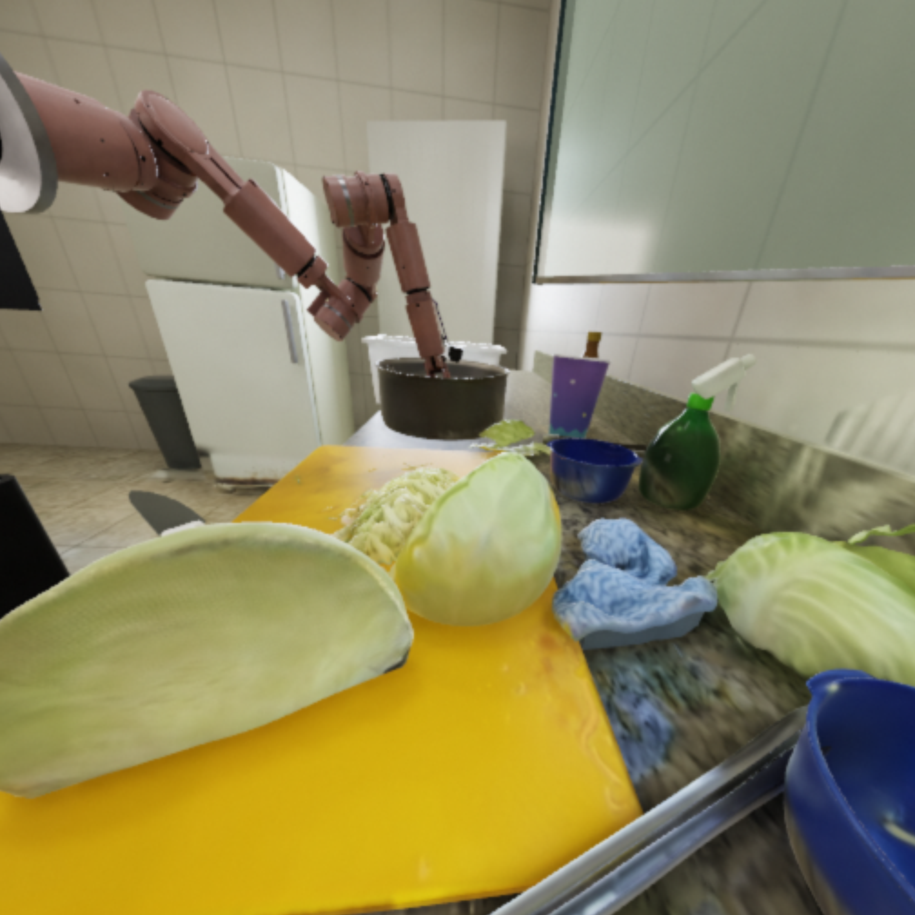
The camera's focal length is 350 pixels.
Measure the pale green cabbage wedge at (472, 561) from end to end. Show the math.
Physical size ≈ 12.3 cm
Endpoints: (420, 615), (549, 485)
Apparent size = √((549 − 420)² + (615 − 485)²) = 183 px
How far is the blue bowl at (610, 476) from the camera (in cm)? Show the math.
Physical size ≈ 9.8 cm
Endpoints: (550, 470), (633, 470)
Apparent size = 633 − 550 = 83 px
Distance from the camera = focal length × physical size / apparent size = 350 × 9.8 / 83 = 41.3 cm
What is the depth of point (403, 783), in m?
0.15
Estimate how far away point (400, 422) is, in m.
0.60
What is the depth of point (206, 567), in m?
0.13
